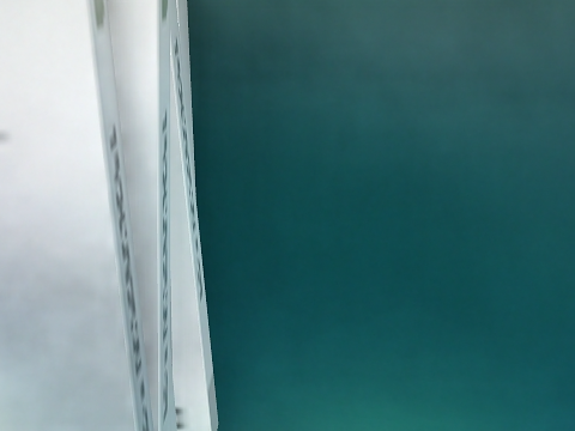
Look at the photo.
- Quick one: depth of the spot at pixel 156,232?
(A) 94.3 cm (B) 27.9 cm (C) 15.2 cm (D) 51.3 cm
- C
- The spot at pixel 156,232 and the spot at pixel 104,359: distance?
- 2.3 cm.
- The spot at pixel 156,404 from the spot at pixel 40,161, distance?
(A) 8.3 cm (B) 12.6 cm (C) 3.6 cm (D) 5.5 cm
- D
- i need the depth for the spot at pixel 156,404
(A) 30.2 cm (B) 16.3 cm
- B
- So how far away from us is the spot at pixel 147,211 in this picture?
(A) 10.5 cm (B) 7.4 cm (C) 5.2 cm (D) 15.0 cm
- D
- Going by depth from the camera, is the spot at pixel 104,359 the nearer one relative to the spot at pixel 206,374?
(A) No (B) Yes
- B
- How much distance separates the camera from the spot at pixel 155,31?
(A) 44.7 cm (B) 20.6 cm (C) 30.3 cm (D) 14.0 cm
- D
